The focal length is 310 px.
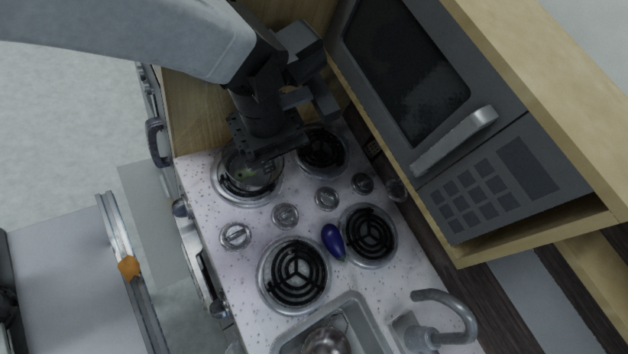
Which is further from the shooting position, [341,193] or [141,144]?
[141,144]

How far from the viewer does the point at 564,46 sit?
303 millimetres

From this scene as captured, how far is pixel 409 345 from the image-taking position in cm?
51.9

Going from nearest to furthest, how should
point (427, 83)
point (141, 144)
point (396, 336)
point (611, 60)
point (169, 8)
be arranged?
point (169, 8), point (427, 83), point (611, 60), point (396, 336), point (141, 144)

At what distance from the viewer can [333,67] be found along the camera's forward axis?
1.515 feet

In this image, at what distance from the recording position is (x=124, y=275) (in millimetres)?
417

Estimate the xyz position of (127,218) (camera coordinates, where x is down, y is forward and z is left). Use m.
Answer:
(0.133, 1.071, 0.603)

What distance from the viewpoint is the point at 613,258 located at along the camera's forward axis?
33.7 cm

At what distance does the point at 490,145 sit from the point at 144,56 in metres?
0.296

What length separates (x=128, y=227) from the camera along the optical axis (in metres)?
1.060

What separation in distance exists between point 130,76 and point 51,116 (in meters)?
0.301

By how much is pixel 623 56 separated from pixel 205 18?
19.18 inches

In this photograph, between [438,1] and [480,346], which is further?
[480,346]

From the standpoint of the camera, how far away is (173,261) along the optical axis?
105.2 centimetres

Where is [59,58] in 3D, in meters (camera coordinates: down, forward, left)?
(-0.456, 1.247, 0.965)

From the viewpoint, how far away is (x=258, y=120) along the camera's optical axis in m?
0.390

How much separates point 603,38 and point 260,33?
43.4 cm

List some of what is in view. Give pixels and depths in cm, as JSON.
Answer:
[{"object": "tap spout", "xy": [421, 293], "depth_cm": 44.9}, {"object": "silver metal bowl", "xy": [325, 352], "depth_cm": 56.5}, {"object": "microwave door", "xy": [405, 86], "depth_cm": 36.1}, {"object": "purple eggplant", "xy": [335, 243], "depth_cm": 55.4}]
